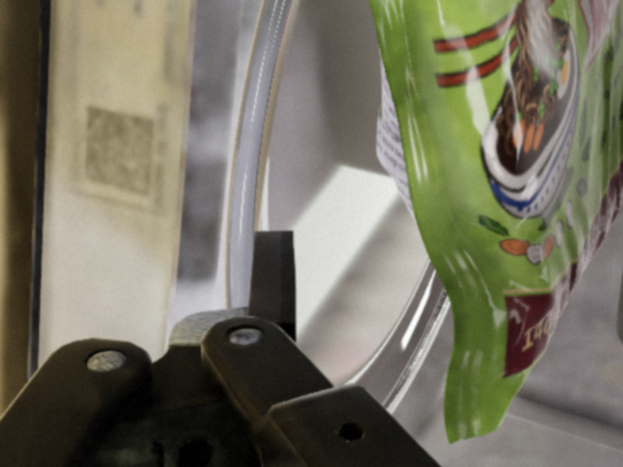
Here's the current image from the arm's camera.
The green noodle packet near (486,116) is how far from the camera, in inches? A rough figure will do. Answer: 8 inches
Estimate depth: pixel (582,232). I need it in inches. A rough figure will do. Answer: 11 inches
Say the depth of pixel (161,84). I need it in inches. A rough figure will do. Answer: 6 inches
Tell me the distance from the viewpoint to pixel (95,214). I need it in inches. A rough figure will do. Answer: 7 inches
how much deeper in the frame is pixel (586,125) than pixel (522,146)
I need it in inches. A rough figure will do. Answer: 2 inches
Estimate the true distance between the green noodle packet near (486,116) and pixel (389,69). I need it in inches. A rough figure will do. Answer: 1 inch
